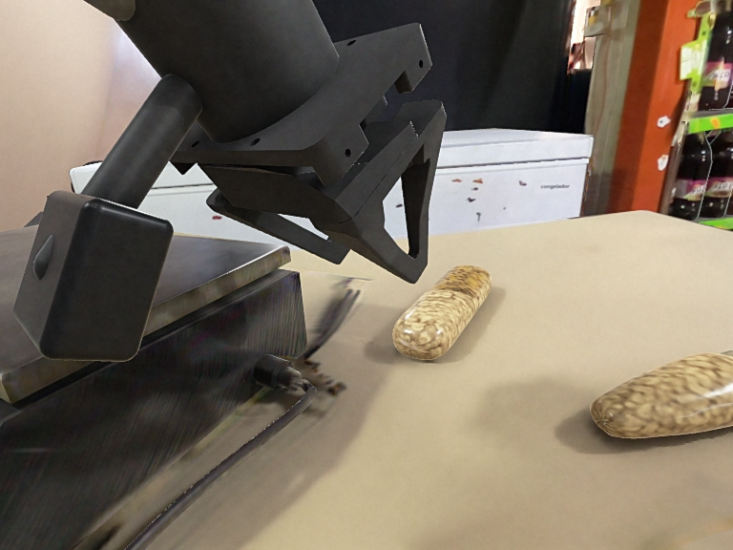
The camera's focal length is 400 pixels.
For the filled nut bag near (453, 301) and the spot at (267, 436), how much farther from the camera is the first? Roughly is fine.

~14 centimetres

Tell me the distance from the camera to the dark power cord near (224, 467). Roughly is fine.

~19 centimetres

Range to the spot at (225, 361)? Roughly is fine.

~25 centimetres

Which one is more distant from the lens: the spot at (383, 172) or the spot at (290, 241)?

The spot at (290, 241)

